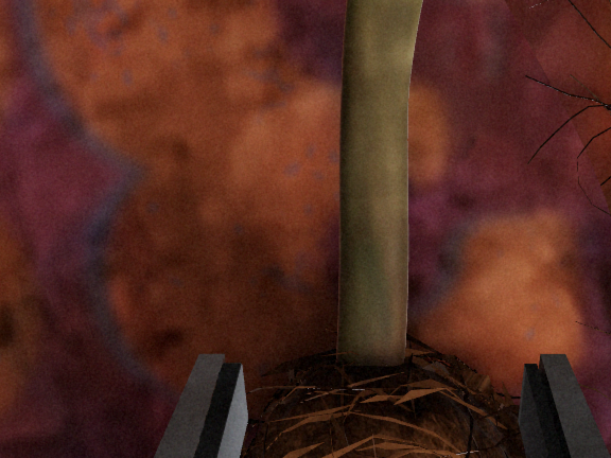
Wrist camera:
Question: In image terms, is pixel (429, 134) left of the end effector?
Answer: no

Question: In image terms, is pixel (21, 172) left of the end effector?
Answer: yes

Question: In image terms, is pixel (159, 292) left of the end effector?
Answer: yes

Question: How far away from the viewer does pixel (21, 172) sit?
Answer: 8.5 inches

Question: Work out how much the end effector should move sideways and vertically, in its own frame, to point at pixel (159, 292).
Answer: 2.6 inches to the left / 1.6 inches down

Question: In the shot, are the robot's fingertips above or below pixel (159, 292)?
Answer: below

